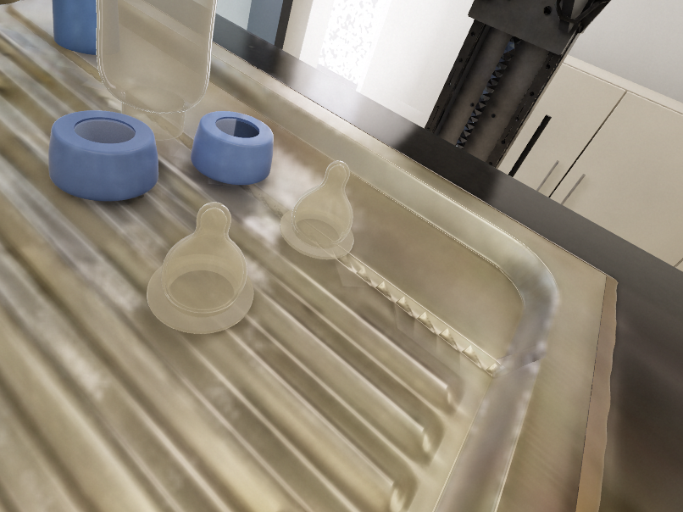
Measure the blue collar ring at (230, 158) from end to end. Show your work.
Actual span ≈ 4.2 cm
Endpoints: (194, 140), (272, 156)
Span in pixels = √((272 - 194)² + (156 - 140)²) = 80 px
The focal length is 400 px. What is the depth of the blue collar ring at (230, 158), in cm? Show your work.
Distance from the camera = focal length · actual span / span in pixels = 400 · 4.2 / 80 = 21.0 cm
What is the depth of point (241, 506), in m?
0.108
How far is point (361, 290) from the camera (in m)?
0.187
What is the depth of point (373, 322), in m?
0.170
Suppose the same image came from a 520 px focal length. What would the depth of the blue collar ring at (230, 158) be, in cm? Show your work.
Distance from the camera = focal length · actual span / span in pixels = 520 · 4.2 / 80 = 27.3 cm
